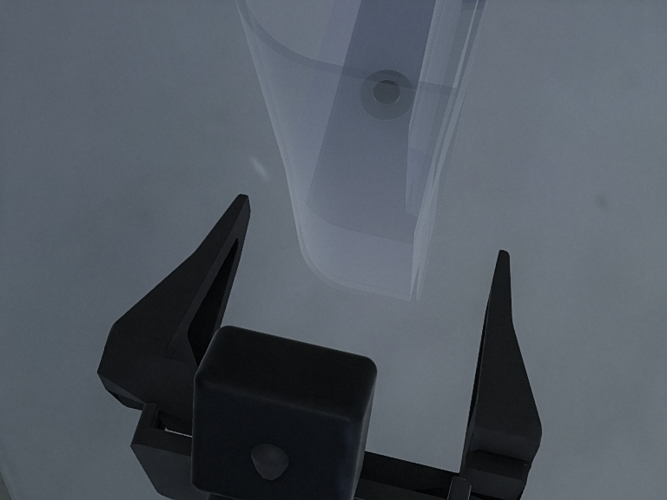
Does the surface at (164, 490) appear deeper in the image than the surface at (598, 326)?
nope
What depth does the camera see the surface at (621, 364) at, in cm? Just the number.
52
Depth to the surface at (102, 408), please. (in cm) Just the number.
52
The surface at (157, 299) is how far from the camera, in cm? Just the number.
39
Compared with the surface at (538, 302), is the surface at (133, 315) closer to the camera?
yep
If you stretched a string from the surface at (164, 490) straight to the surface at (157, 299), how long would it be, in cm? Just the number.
7
